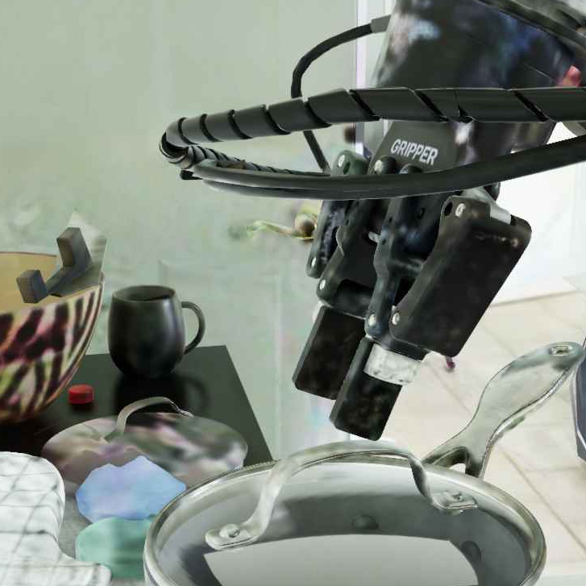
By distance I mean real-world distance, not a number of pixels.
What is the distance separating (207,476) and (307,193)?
896mm

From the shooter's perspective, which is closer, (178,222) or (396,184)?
(396,184)

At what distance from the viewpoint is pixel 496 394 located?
2.201ft

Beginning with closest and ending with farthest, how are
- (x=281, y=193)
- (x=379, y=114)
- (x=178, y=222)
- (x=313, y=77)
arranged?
1. (x=379, y=114)
2. (x=281, y=193)
3. (x=313, y=77)
4. (x=178, y=222)

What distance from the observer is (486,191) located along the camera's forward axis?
0.472 metres

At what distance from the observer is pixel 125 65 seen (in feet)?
6.210

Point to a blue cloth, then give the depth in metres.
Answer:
(141, 479), 1.261 metres

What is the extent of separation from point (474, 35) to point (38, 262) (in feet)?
3.924

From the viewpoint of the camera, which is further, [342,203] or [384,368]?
[342,203]

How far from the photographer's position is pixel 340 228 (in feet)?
1.728

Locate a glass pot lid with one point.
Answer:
[417,575]

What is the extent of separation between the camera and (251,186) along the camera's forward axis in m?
0.433

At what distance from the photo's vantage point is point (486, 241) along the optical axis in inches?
17.57

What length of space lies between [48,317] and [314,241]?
0.866 metres

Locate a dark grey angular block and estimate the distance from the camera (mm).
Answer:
(79, 233), 1472 mm

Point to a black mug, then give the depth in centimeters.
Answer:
(151,323), 159.8 centimeters

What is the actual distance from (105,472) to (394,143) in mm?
826

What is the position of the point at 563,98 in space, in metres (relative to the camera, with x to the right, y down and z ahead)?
(0.081, -0.058, 0.380)

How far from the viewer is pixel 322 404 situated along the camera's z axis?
1.915 m

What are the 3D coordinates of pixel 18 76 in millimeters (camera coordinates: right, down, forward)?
(-420, -331, 1969)

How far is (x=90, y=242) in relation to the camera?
1.635 m
